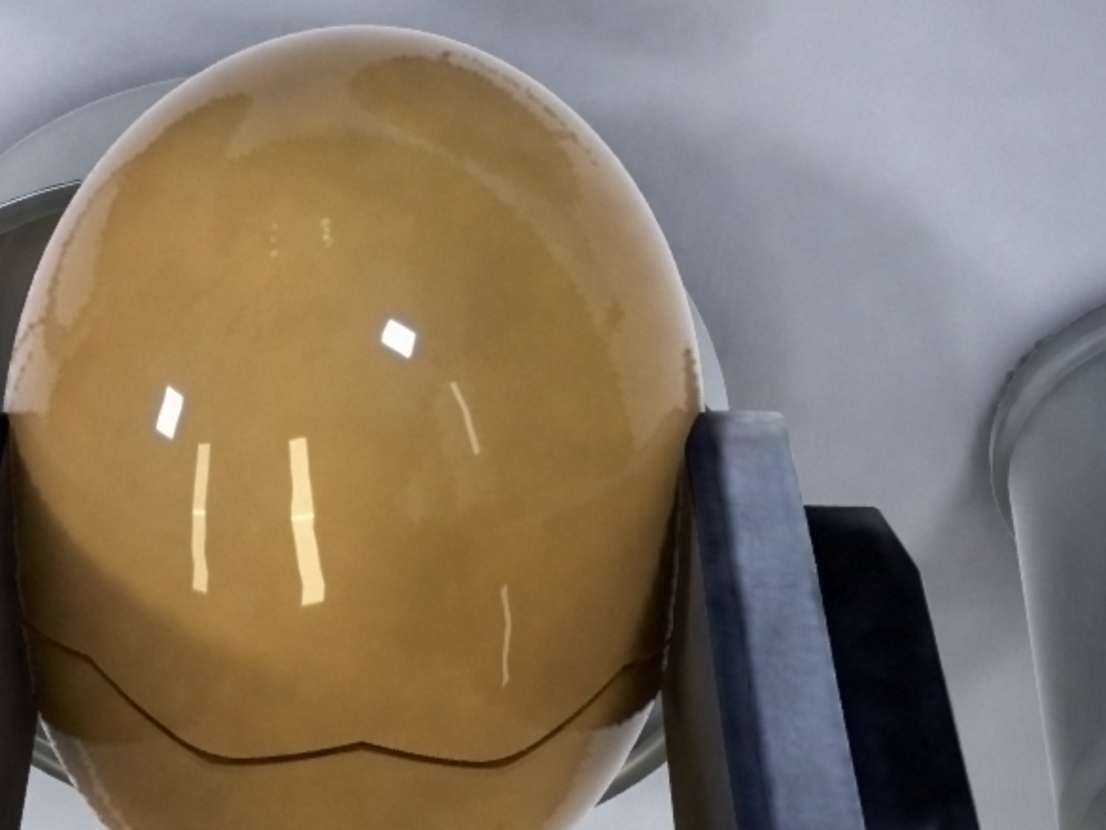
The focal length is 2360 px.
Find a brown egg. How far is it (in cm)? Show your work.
Position in the image: (384, 365)
Edges: (348, 744), (359, 24)
Size in the image = √((359 - 348)² + (744 - 24)²) = 720 px
Real size ≈ 4.1 cm
Depth = focal length × real size / size in the image = 2360 × 4.1 / 720 = 13.4 cm
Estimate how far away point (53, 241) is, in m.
0.14
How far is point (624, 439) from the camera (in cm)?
13.3
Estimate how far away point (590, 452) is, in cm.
13.1
